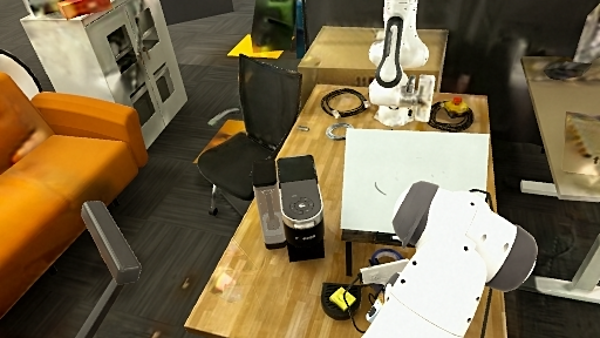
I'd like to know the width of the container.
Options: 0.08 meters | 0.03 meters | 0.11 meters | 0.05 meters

0.08 meters

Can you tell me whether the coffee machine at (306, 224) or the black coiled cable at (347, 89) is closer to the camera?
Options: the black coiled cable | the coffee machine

the coffee machine

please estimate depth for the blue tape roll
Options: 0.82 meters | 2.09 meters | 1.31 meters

1.31 meters

